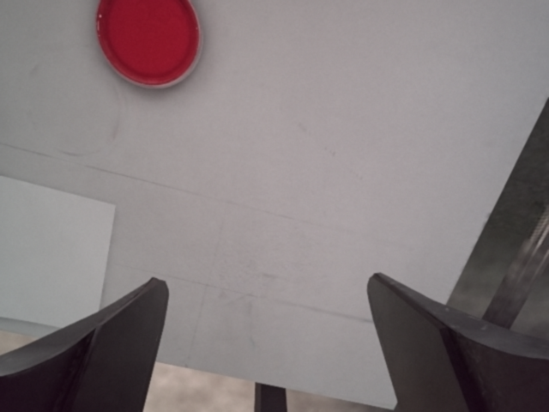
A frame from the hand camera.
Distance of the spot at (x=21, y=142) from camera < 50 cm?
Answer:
Yes
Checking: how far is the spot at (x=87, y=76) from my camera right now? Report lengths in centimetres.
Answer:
About 28.5 cm
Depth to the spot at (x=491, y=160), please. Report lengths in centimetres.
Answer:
About 31.5 cm
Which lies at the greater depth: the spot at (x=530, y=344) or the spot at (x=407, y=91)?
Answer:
The spot at (x=407, y=91)
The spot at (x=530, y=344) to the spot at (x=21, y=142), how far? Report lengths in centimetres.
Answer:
About 36.7 cm
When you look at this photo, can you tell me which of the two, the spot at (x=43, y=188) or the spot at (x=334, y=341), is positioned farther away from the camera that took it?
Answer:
The spot at (x=334, y=341)
